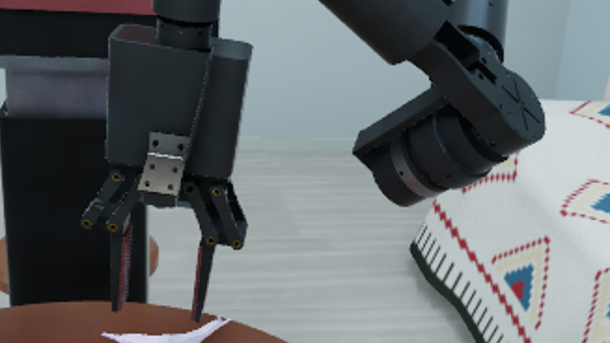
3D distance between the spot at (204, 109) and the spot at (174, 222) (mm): 1931
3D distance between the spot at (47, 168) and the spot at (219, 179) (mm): 392
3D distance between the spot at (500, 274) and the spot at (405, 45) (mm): 1355
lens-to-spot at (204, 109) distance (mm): 596
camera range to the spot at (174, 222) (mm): 2492
